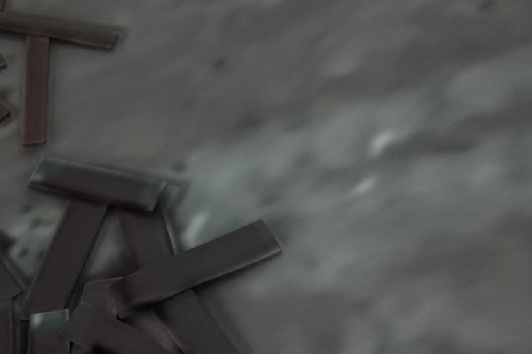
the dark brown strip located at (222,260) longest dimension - 7.1 cm
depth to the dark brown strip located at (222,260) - 81.4 cm
